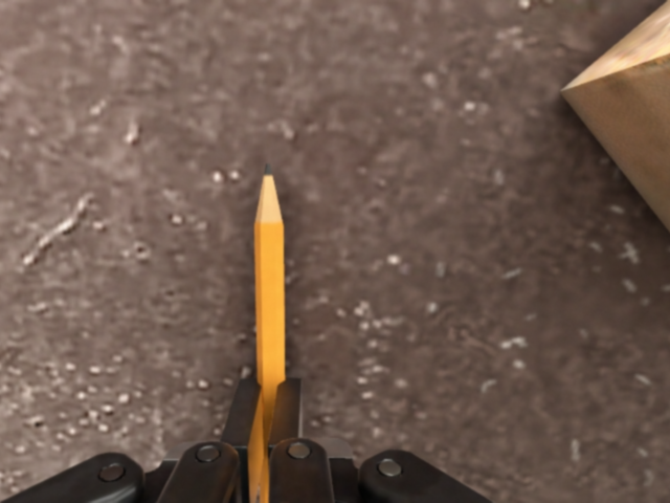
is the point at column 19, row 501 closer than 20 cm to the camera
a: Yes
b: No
a
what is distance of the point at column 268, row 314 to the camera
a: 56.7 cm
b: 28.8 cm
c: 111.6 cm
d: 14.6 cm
d
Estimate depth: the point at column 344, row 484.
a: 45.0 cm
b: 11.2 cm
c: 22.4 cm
b
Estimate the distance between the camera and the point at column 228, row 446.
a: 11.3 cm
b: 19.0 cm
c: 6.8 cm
a
